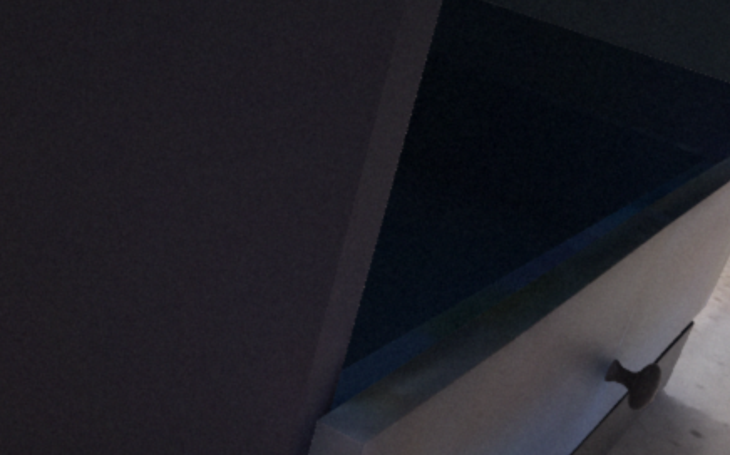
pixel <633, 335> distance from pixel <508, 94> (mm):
302
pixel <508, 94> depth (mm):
803
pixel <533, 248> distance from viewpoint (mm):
740
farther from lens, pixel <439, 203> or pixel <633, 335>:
pixel <439, 203>
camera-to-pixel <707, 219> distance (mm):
609
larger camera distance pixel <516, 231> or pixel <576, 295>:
pixel <516, 231>
